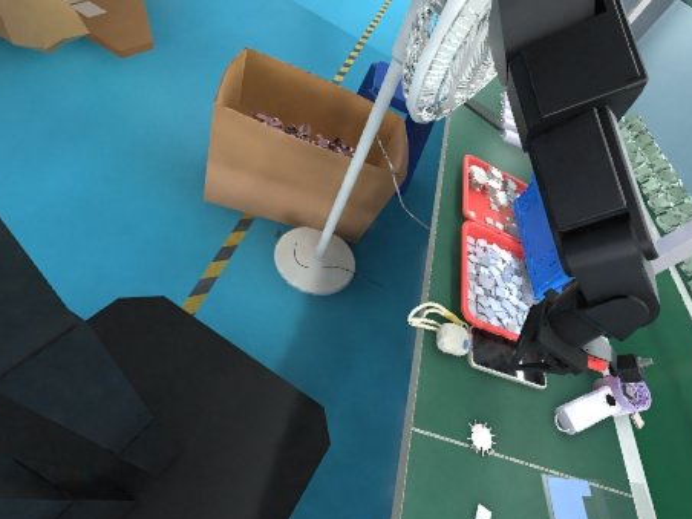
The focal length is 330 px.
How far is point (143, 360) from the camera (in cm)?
72.3
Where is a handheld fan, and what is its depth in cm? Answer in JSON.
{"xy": [577, 414], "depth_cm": 52.2}
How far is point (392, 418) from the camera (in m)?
1.132
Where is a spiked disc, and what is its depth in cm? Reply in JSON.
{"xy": [481, 434], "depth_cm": 46.0}
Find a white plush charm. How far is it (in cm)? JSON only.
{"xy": [450, 342], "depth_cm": 49.1}
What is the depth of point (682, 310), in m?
0.927
